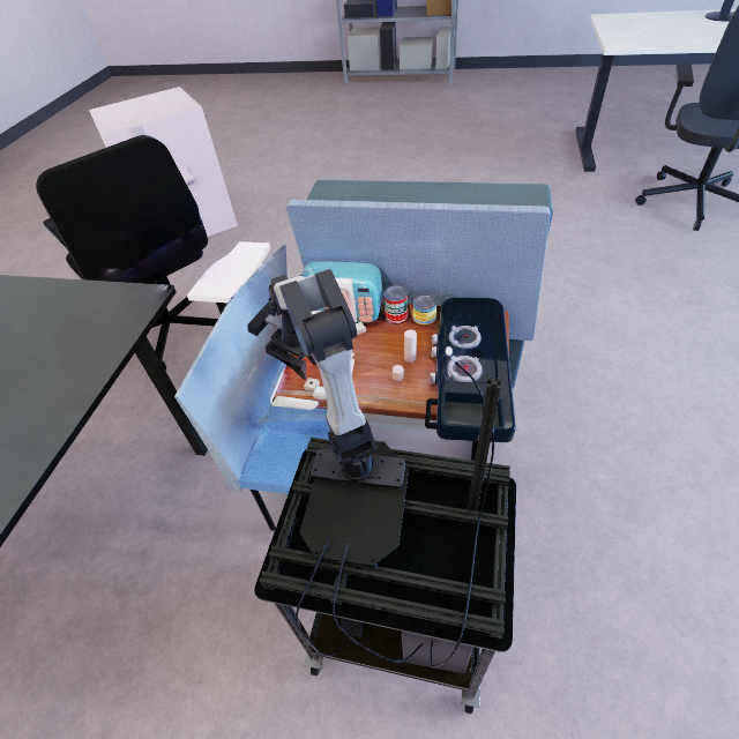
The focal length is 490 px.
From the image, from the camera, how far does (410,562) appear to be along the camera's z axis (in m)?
0.995

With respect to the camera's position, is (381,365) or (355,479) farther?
(381,365)

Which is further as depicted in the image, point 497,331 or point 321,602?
point 497,331

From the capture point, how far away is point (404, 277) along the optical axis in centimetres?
141.6

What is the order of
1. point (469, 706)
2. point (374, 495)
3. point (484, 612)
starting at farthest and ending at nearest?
point (469, 706), point (374, 495), point (484, 612)

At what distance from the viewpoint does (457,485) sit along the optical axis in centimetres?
110.4

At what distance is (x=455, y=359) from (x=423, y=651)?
70.9cm

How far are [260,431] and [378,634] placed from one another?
66.5 cm

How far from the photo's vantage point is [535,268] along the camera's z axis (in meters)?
1.315

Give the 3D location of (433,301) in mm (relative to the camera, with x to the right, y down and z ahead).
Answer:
(182, -192, 1404)

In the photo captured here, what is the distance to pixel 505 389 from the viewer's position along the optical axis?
1178 mm

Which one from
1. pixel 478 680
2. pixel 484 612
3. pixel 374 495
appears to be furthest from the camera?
pixel 478 680

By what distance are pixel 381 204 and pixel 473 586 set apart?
914mm

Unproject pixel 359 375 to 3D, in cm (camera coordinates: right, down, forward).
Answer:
(-2.6, 1.7, 130.0)

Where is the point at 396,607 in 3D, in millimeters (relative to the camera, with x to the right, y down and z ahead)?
(50, 435, 902)

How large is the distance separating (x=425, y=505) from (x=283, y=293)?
532 mm

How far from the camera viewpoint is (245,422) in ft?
4.709

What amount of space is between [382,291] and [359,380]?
30.7 cm

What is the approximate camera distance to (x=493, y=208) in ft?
4.014

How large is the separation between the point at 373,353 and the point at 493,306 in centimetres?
36.2

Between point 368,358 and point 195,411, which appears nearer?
point 195,411

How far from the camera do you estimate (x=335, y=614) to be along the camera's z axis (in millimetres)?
940

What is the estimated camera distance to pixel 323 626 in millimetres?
1375
